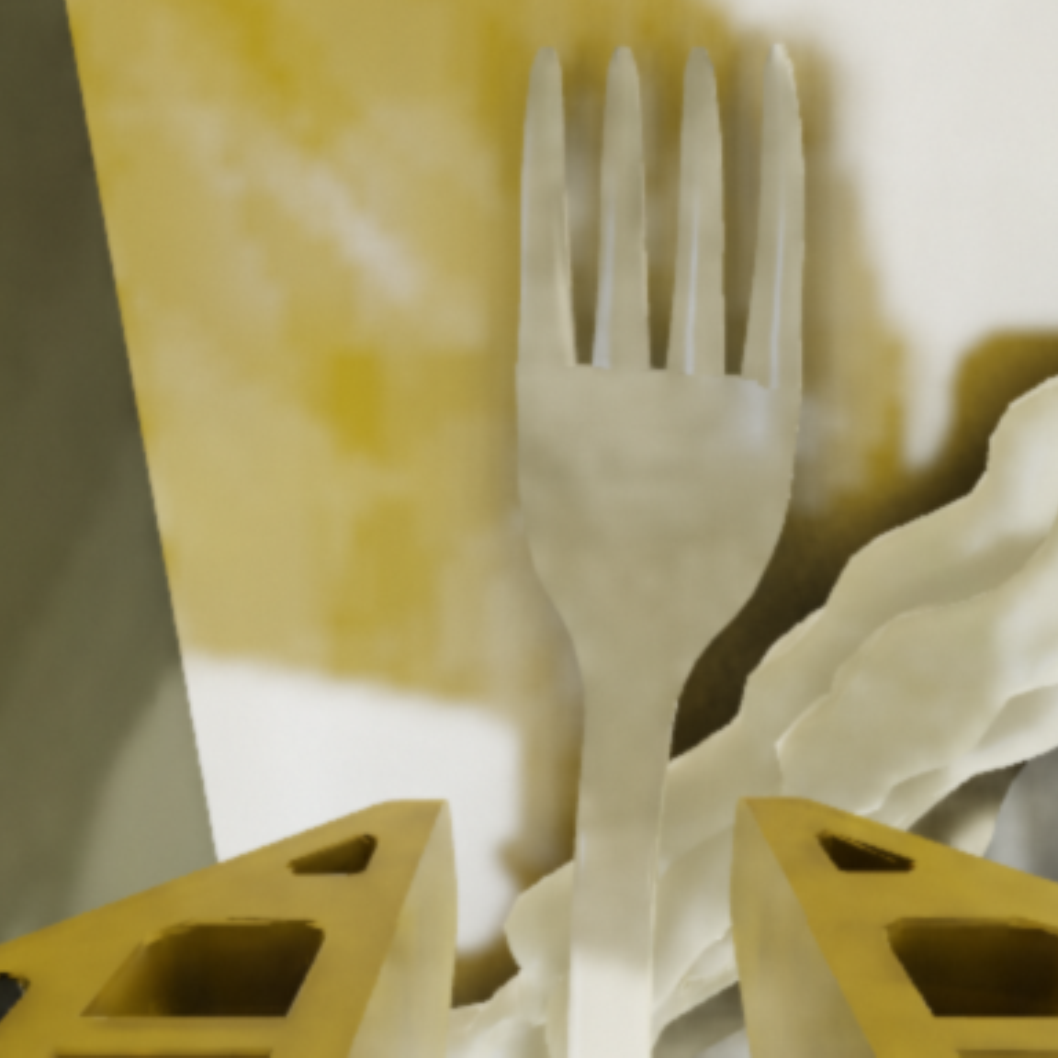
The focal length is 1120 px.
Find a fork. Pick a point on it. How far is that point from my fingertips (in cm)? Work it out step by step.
Where the fingertips would meet: pixel (593, 849), depth ≈ 9.3 cm
Fork: pixel (681, 533), depth ≈ 9.8 cm
Forward = object depth - fingertip depth = 9.8 - 9.3 = 0.5 cm
Right of the fingertips ≈ 0.8 cm
Down from the fingertips ≈ -2.6 cm
Straight-line distance = sqrt(forward^2 + right^2 + down^2) = sqrt(0.5^2 + 0.8^2 + (-2.6)^2) = 2.8 cm
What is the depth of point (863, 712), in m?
0.093
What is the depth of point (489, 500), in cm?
10.8
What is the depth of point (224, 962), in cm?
7.1
